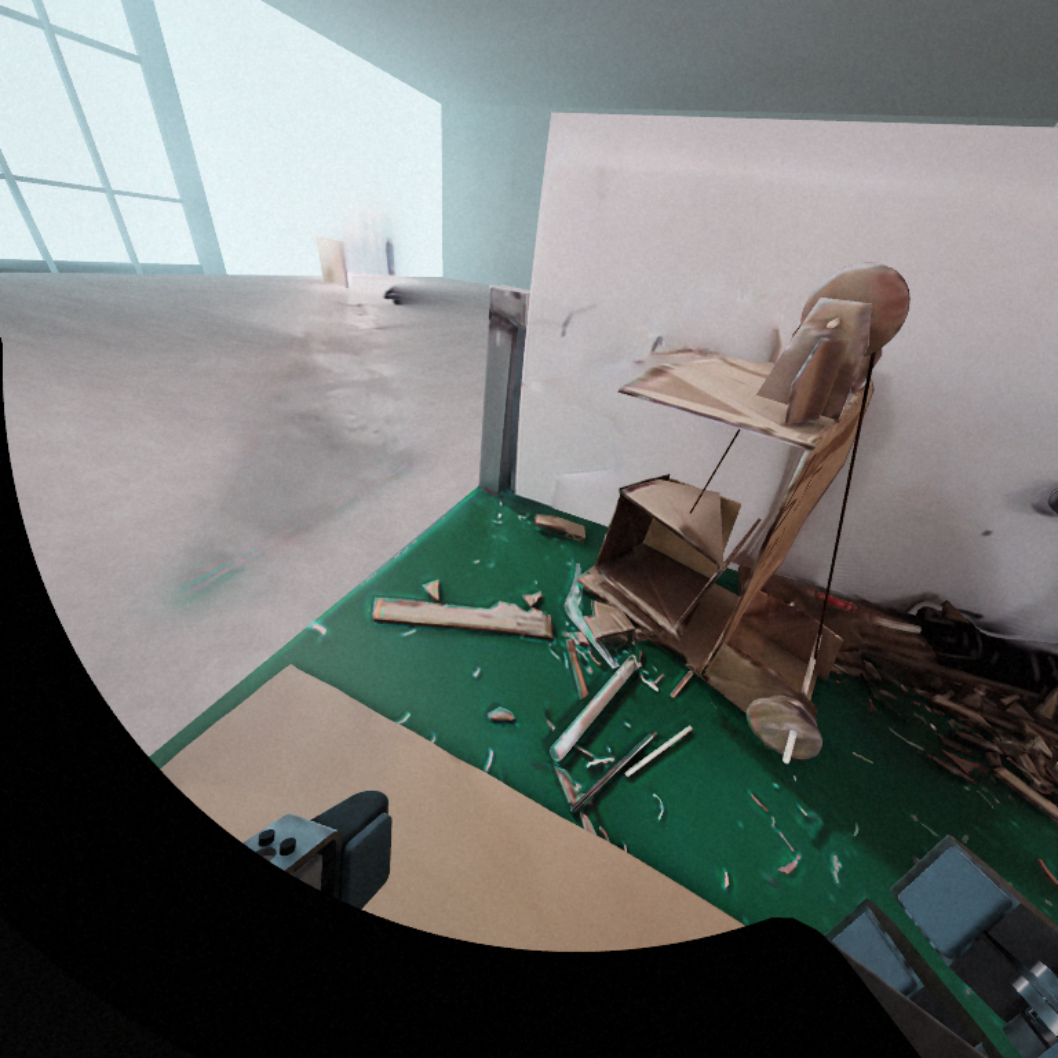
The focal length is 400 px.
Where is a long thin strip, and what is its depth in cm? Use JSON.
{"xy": [561, 751], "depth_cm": 31.4}
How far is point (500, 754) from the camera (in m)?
0.32
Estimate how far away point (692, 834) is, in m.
0.29
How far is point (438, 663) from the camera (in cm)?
37.9
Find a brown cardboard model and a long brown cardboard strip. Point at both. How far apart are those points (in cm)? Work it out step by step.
Brown cardboard model: at (779, 655), depth ≈ 42.2 cm
Long brown cardboard strip: at (402, 609), depth ≈ 41.9 cm
Gap in the image plane ≈ 40.0 cm
Depth gap = 42.2 − 41.9 = 0.3 cm
Distance = √(gap in the image plane² + depth gap²) = √(40.0² + 0.3²) = 40.0 cm
